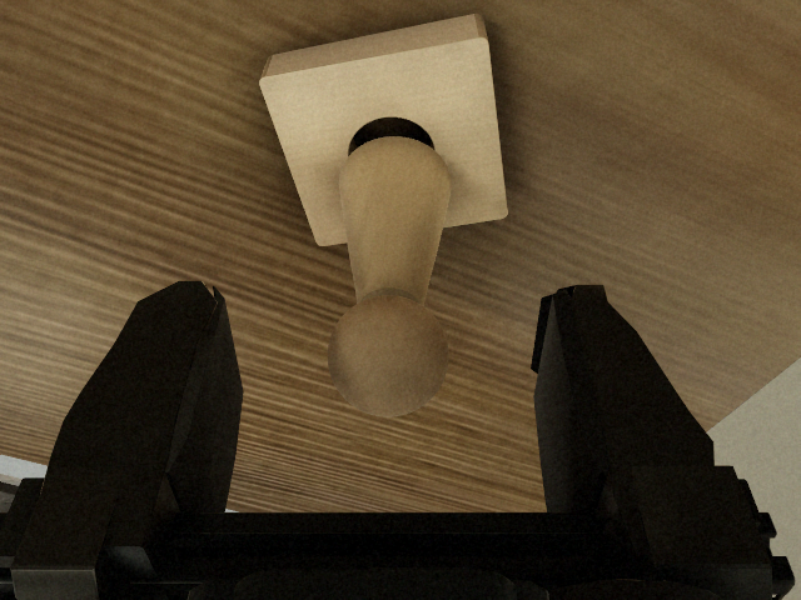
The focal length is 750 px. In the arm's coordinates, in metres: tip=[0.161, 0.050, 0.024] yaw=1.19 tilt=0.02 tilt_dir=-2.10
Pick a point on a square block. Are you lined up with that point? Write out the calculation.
Square block: at (416, 68)
Spot straight below the gripper: (395, 181)
Gap right in the picture: about 0.004 m
Gap up in the picture: about 0.025 m
Picture right, in the arm's axes = (cos(yaw), sin(yaw)) = (cos(1.19), sin(1.19)) = (0.372, 0.928)
Picture up, in the arm's axes = (-sin(yaw), cos(yaw)) = (-0.928, 0.372)
Move = gap right * picture right + gap up * picture up = 0.004 * (0.372, 0.928) + 0.025 * (-0.928, 0.372) = (-0.022, 0.013) m
New position = tip + move = (0.161, 0.050) + (-0.022, 0.013) = (0.139, 0.063) m
Length of the move = sqrt((-0.022)^2 + 0.013^2) = 0.026 m
Lined up (within 0.02 m)? 0.026 >= 0.02, so no
